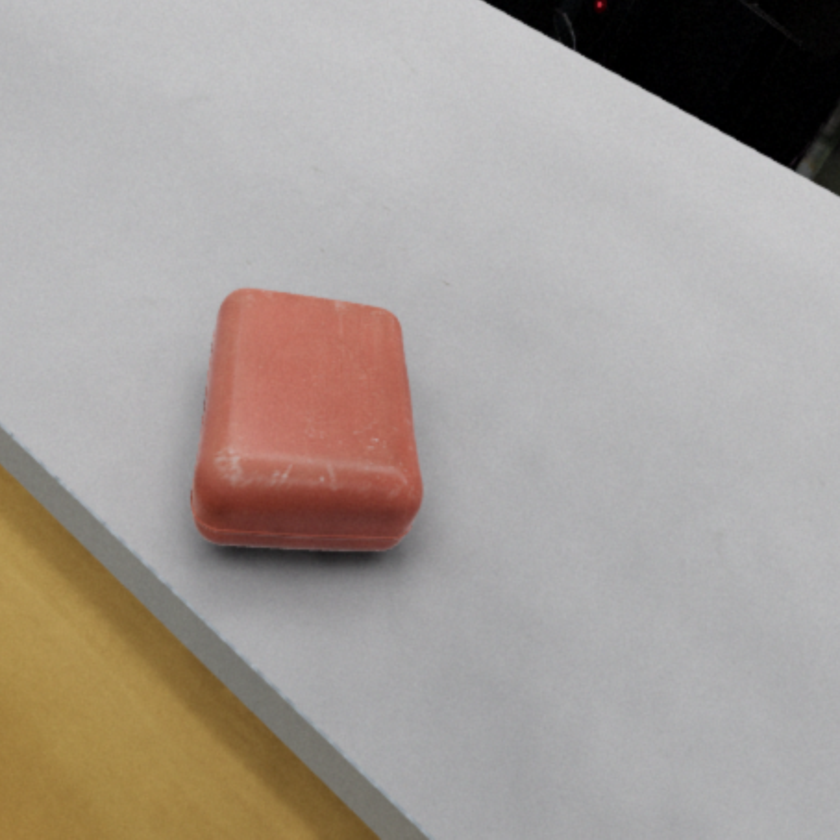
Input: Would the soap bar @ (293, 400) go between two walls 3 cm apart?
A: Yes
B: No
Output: B
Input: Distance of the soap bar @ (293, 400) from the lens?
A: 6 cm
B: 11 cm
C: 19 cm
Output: C
